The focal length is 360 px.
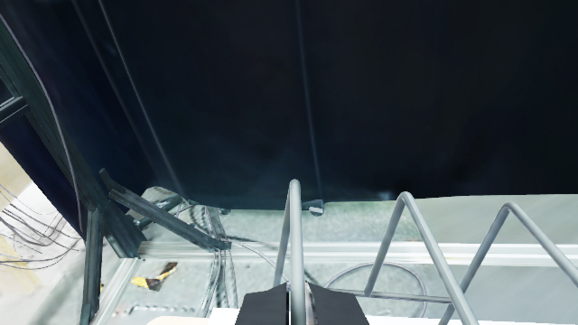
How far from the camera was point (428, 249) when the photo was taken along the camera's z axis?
13.7 centimetres

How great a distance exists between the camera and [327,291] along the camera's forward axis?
0.326 feet

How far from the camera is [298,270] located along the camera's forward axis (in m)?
0.117

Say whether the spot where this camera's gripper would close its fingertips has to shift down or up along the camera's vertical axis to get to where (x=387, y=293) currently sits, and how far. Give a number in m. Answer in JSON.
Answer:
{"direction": "down", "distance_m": 0.030}

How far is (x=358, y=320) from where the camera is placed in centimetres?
7.8

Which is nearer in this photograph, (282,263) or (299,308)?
(299,308)

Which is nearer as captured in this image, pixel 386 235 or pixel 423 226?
pixel 423 226

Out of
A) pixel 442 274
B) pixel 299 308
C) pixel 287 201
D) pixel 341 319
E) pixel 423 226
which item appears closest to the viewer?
pixel 341 319

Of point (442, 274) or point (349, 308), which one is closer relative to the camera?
point (349, 308)

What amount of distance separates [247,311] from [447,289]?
0.241 feet

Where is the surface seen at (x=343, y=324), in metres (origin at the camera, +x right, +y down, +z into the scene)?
(0.012, 0.034, 0.076)

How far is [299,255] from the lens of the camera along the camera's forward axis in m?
0.123

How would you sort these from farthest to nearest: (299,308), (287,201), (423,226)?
(287,201) > (423,226) > (299,308)

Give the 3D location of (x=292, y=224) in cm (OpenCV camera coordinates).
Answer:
(0.1, 2.4, 13.8)

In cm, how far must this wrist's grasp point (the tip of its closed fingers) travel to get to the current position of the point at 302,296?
2.5

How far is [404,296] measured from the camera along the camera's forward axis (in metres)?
0.206

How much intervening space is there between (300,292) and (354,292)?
10.7cm

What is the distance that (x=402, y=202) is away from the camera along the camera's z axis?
172 millimetres

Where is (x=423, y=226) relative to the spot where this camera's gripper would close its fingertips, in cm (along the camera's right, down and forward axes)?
(5.2, -1.9, 1.5)

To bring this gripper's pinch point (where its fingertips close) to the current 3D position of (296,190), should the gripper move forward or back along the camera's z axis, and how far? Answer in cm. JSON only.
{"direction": "forward", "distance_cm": 2.4}

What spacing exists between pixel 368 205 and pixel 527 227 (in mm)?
1309

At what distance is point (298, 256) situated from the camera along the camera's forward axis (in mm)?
122

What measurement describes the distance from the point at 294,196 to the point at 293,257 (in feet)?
0.116

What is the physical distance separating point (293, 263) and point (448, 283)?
0.174ft

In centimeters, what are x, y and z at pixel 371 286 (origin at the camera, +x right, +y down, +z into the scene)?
(4.6, 6.9, 20.0)

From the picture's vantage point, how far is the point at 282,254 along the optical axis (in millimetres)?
188
